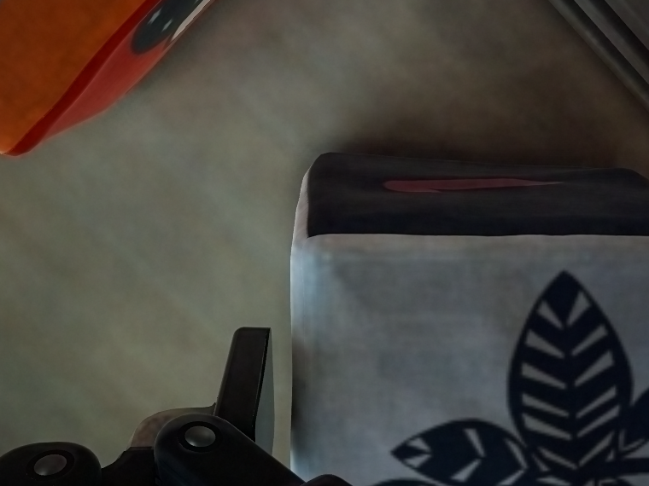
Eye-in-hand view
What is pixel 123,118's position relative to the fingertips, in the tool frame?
Go 3.3 inches left, 1.5 inches up and 1.9 inches forward.
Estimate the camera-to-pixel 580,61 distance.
The depth is 7.9 inches.
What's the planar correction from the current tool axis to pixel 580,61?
About 1.2 inches right and 2.1 inches up.
